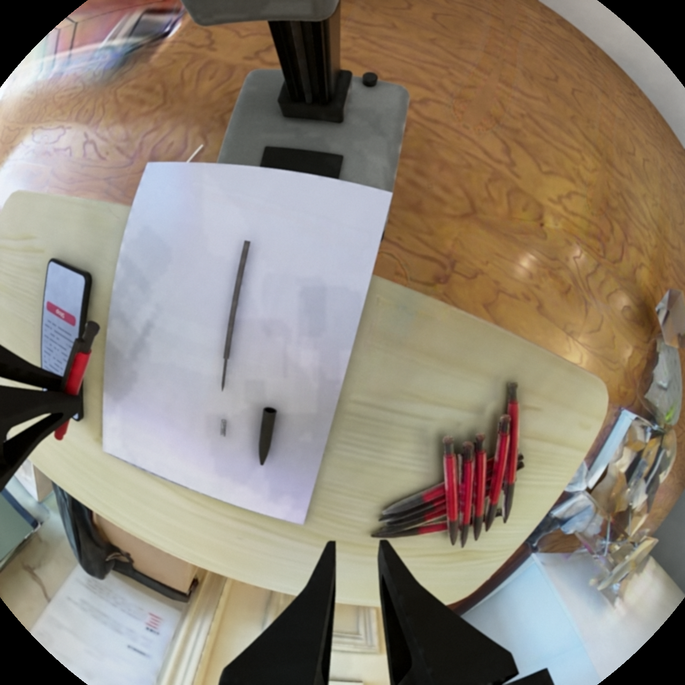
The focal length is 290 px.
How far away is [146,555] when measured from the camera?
14.87 inches

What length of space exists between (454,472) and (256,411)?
0.164 meters

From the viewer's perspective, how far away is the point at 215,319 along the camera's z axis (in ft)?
0.654

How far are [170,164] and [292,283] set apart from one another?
0.466 feet

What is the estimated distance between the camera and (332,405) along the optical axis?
214 millimetres

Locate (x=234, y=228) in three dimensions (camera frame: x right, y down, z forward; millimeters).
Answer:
(-75, -79, 186)

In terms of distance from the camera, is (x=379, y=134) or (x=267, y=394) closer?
(x=267, y=394)

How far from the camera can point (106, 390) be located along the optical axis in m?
0.210

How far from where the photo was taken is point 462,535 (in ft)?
0.758

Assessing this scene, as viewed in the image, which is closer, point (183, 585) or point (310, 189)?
point (310, 189)

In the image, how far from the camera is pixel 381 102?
579mm

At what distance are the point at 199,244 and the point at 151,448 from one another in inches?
7.45

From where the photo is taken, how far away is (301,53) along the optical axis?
0.329 m

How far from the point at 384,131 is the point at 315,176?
0.603 meters

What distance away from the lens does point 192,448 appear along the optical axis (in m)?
0.223

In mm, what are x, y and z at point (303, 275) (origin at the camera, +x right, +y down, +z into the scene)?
(-26, -45, 194)

